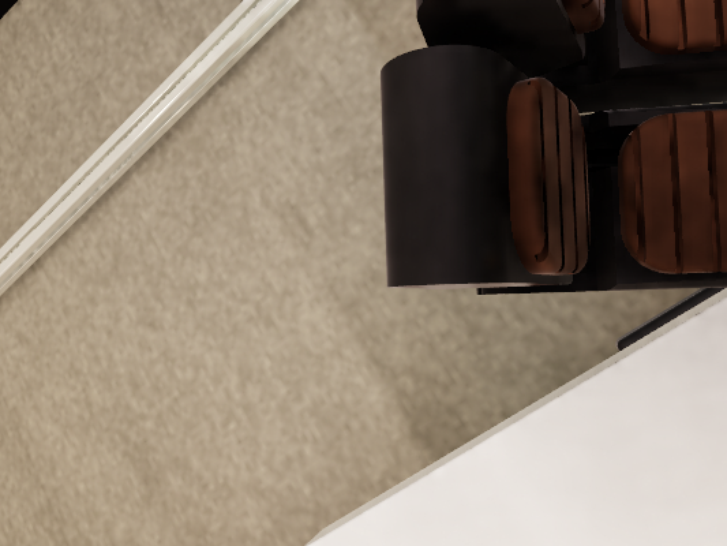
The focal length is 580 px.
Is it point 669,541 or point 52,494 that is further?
point 52,494

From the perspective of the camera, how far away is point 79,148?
3.398ft

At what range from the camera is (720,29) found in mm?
62

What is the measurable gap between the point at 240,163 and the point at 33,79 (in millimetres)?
480

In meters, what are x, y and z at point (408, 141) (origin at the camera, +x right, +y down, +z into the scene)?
(0.004, -0.011, 0.048)

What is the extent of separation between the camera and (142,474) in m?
0.960

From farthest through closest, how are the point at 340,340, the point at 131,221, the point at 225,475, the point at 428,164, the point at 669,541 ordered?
1. the point at 131,221
2. the point at 225,475
3. the point at 340,340
4. the point at 669,541
5. the point at 428,164

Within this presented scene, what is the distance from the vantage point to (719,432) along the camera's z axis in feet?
0.484

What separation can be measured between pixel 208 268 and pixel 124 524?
17.68 inches

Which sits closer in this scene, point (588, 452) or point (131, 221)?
point (588, 452)

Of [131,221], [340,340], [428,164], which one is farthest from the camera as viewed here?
[131,221]

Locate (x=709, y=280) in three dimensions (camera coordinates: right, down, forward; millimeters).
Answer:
(38, 1, 64)

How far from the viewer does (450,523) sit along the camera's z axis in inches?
6.70

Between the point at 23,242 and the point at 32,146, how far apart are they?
0.198m

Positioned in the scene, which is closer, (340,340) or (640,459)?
(640,459)

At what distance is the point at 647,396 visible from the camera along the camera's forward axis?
154 mm

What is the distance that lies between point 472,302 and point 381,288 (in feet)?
0.432

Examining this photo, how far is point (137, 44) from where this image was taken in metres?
1.001

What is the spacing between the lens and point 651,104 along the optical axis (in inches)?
3.03

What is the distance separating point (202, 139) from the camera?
94.7cm

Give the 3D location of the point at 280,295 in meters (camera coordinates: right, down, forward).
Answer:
(-0.126, 0.034, 0.886)

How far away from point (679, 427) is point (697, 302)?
56.0 centimetres

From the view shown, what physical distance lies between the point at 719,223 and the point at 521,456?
0.386 ft
